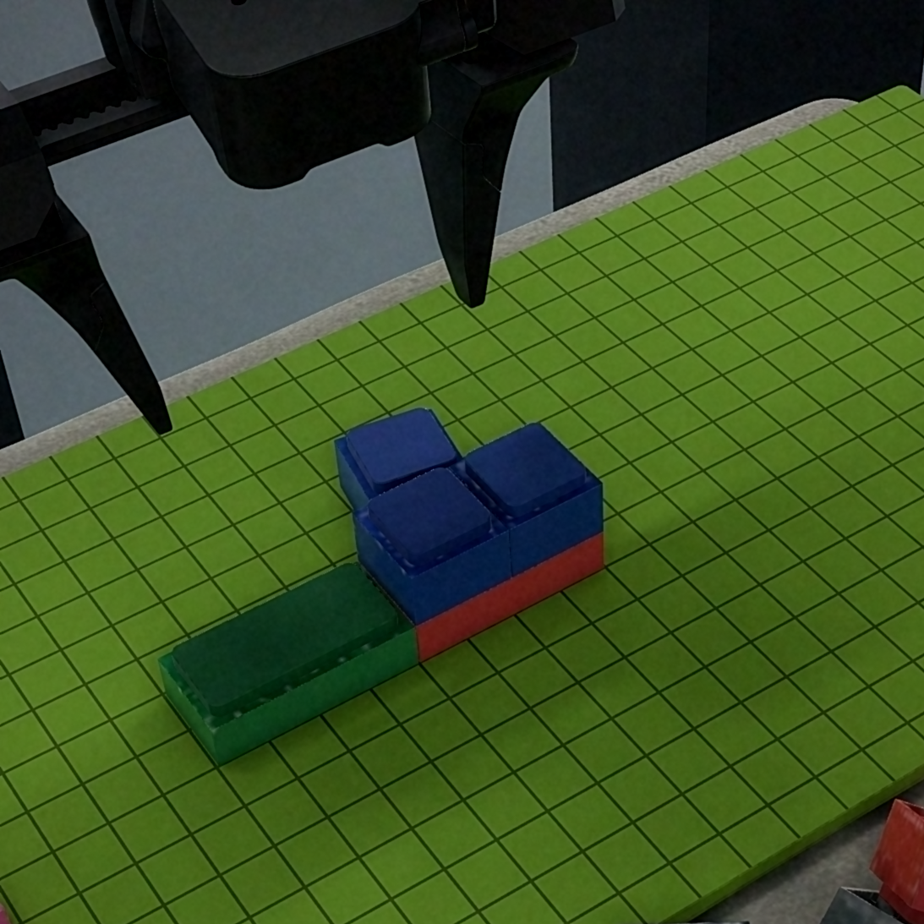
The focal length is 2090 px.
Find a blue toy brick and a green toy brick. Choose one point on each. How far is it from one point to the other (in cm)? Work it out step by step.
Blue toy brick: at (441, 523), depth ≈ 57.4 cm
Green toy brick: at (268, 668), depth ≈ 56.4 cm
Gap in the image plane ≈ 6.0 cm
Depth gap = 57.4 - 56.4 = 1.0 cm
Total distance = √(gap in the image plane² + depth gap²) = √(6.0² + 1.0²) = 6.1 cm
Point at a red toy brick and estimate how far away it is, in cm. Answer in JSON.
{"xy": [429, 631], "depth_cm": 58.4}
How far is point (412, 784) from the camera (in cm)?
56.0
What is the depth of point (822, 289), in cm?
70.3
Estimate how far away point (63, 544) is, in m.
0.628
